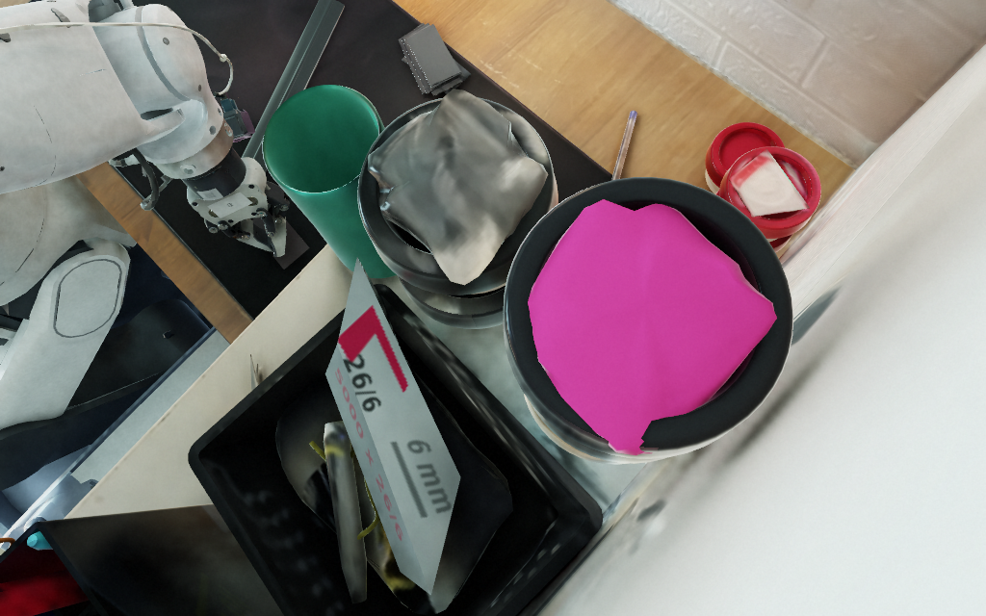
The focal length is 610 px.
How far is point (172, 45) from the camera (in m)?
0.469
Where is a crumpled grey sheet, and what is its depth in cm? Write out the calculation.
Position in the image: (471, 192)
Endpoints: (408, 231), (511, 125)
Apparent size = √((511 - 408)² + (231 - 125)²) = 148 px
True size ≈ 5.5 cm
Depth = focal length × true size / apparent size = 610 × 5.5 / 148 = 22.7 cm
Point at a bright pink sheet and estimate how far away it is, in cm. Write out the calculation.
Position in the image: (654, 307)
Endpoints: (556, 244), (714, 393)
Apparent size = √((714 - 556)² + (393 - 244)²) = 217 px
True size ≈ 5.5 cm
Depth = focal length × true size / apparent size = 610 × 5.5 / 217 = 15.5 cm
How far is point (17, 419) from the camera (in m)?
1.001
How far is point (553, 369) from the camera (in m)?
0.156
